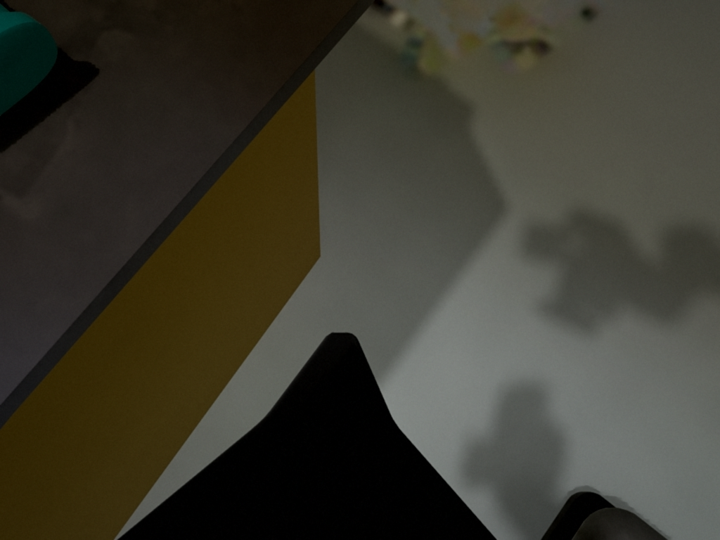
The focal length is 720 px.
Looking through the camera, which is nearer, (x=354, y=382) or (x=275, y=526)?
(x=275, y=526)

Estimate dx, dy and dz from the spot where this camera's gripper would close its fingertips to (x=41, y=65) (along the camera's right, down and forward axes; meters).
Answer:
(-0.109, -0.087, 0.134)

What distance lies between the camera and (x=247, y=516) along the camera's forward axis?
2.45 inches

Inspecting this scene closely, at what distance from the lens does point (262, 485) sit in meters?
0.067

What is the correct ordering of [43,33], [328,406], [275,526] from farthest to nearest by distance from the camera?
[43,33] > [328,406] > [275,526]

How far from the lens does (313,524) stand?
7.3 centimetres

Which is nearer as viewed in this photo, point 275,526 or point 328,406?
point 275,526

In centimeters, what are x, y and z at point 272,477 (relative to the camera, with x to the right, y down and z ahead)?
(-0.8, 2.0, 6.9)

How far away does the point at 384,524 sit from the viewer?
0.201 ft

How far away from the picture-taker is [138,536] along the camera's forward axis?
5.9cm

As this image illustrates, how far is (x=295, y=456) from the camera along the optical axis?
7.3 cm

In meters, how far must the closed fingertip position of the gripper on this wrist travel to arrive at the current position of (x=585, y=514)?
0.843

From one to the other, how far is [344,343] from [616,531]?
2.565 feet

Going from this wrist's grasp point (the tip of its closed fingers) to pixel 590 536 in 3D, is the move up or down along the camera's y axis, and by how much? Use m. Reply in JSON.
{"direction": "down", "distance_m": 0.281}

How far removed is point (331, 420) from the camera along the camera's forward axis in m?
0.082

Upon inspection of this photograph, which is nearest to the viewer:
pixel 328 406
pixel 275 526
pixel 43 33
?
pixel 275 526

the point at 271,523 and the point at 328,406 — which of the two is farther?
the point at 328,406

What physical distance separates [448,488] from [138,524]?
0.028 metres

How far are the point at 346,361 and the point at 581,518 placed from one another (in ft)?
2.816

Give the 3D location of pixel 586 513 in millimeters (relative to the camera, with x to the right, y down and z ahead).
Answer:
(273, 294, 865)

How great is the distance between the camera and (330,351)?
0.104m

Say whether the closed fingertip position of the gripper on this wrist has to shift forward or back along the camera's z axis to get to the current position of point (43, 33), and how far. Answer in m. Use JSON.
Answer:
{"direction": "forward", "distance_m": 0.124}

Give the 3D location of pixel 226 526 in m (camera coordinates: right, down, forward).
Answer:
(-0.011, 0.022, 0.061)

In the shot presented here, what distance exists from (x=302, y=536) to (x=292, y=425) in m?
0.017

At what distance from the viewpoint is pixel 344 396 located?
0.088m
